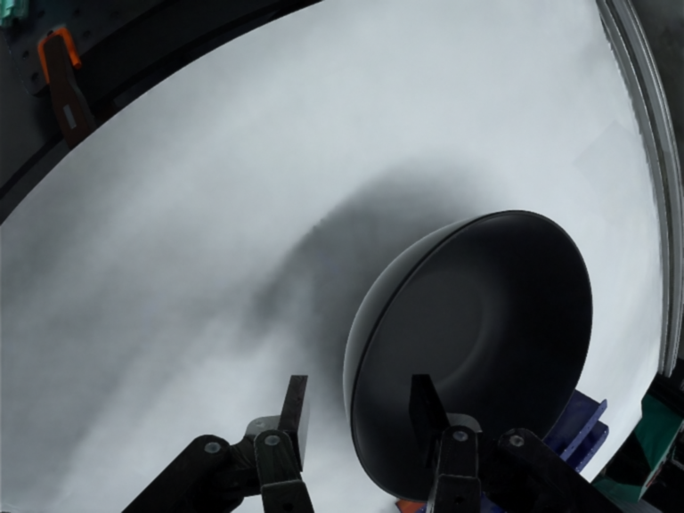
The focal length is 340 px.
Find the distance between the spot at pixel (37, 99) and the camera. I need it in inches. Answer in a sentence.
The z-distance from the camera to the spot at pixel (37, 99) is 6.6 inches.

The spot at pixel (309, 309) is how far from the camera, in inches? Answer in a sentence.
The z-distance from the camera to the spot at pixel (309, 309) is 7.3 inches.

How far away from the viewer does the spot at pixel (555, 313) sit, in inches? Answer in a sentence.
The z-distance from the camera to the spot at pixel (555, 313) is 7.8 inches.

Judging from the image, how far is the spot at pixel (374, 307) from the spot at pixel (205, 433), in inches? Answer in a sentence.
The vector from the spot at pixel (374, 307) to the spot at pixel (205, 433) has a length of 5.0 inches.

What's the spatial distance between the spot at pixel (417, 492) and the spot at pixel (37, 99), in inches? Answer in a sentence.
As the crow flies, the spot at pixel (417, 492) to the spot at pixel (37, 99) is 14.8 inches.

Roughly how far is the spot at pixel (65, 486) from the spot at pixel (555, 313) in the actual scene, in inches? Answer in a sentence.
As the crow flies, the spot at pixel (65, 486) to the spot at pixel (555, 313) is 12.4 inches.

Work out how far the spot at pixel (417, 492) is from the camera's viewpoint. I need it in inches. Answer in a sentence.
The estimated depth of the spot at pixel (417, 492) from the camera is 6.1 inches.

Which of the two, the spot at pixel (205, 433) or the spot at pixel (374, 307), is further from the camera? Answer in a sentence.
Given the spot at pixel (205, 433) and the spot at pixel (374, 307), the farther one from the lens is the spot at pixel (205, 433).

